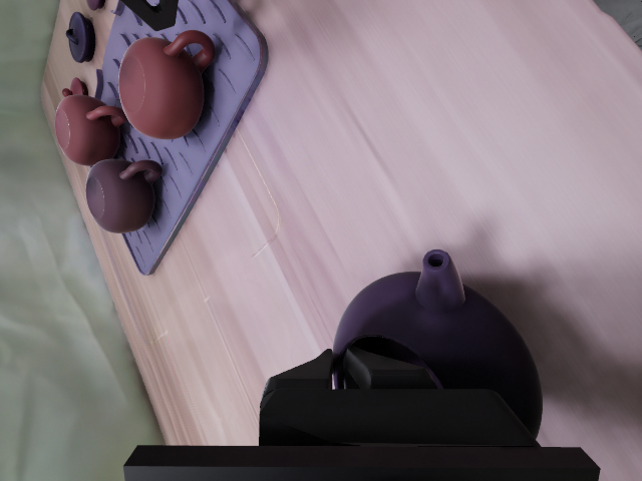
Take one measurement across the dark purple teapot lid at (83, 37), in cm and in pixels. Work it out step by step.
Real span: about 3.4 cm
Opposite edges: (67, 37), (95, 37)
Span in the image = 95 - 67 = 28 px
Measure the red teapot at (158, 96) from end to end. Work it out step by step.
Real span: about 7.8 cm
Opposite edges: (149, 136), (172, 41)
Span in the image = sqrt((172 - 149)^2 + (136 - 41)^2) = 98 px
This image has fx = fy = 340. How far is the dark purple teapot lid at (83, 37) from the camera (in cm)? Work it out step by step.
Distance = focal length * real span / span in the image = 340 * 3.4 / 28 = 41.3 cm
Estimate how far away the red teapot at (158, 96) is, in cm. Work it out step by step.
Distance = focal length * real span / span in the image = 340 * 7.8 / 98 = 27.1 cm
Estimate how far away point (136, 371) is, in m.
0.497
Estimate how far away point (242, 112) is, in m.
0.287
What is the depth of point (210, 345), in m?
0.370
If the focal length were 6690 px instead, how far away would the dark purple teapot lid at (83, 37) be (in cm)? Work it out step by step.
Distance = focal length * real span / span in the image = 6690 * 3.4 / 28 = 812.4 cm
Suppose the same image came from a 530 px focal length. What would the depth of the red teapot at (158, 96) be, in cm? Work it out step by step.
Distance = focal length * real span / span in the image = 530 * 7.8 / 98 = 42.2 cm
